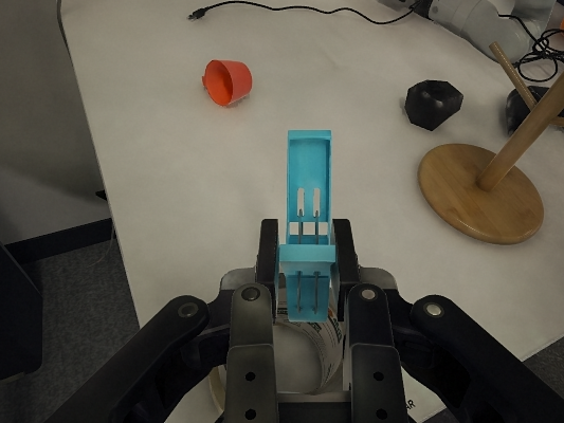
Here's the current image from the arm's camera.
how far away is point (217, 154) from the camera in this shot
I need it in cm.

roughly 47.4 cm

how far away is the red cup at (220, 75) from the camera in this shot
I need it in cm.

roughly 54.0 cm

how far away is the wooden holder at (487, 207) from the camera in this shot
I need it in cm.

roughly 46.4 cm

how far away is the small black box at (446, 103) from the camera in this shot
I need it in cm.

roughly 52.9 cm

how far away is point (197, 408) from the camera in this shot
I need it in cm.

roughly 30.5 cm

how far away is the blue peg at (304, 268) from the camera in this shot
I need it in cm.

roughly 15.8 cm

